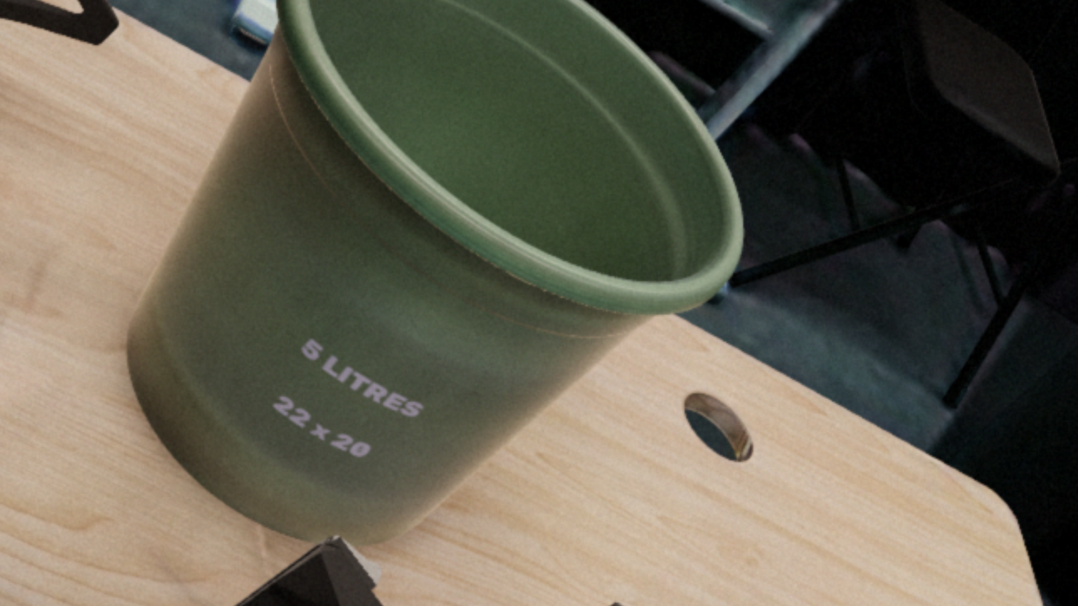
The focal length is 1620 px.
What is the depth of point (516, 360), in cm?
61.3
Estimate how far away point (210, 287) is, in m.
0.648
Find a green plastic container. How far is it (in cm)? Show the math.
Position in the image: (332, 225)
Opposite edges: (209, 163), (623, 339)
Size in the image = sqrt((623 - 209)^2 + (339 - 163)^2) = 450 px
Physical size ≈ 17.9 cm
Distance from the camera = focal length * physical size / size in the image = 1620 * 17.9 / 450 = 64.4 cm
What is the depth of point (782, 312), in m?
2.501
